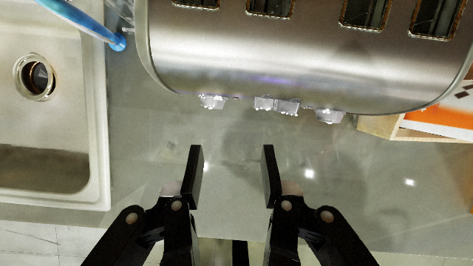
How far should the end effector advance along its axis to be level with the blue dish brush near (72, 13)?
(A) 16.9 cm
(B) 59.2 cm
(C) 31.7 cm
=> A
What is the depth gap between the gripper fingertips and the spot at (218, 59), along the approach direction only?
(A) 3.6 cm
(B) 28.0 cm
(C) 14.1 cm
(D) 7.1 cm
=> D
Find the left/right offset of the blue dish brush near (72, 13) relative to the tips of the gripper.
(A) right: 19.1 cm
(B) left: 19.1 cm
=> B
